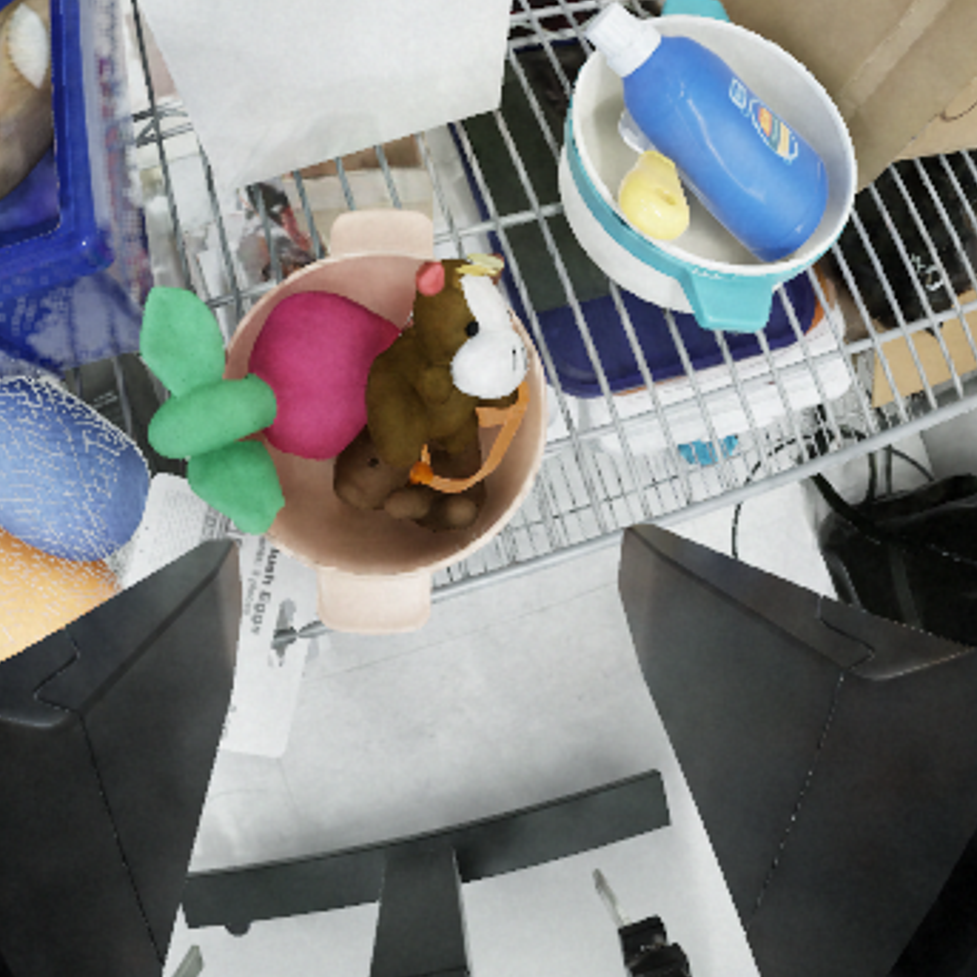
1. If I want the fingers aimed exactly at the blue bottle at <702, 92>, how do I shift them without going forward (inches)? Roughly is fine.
5in to the right, then 3in up
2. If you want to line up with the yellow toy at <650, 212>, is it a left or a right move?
Right
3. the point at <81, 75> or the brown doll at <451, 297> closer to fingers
The brown doll at <451, 297>
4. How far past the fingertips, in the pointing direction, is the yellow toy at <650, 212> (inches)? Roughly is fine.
7in
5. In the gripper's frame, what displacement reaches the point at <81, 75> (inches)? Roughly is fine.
4in to the left, then 3in up, then 6in forward
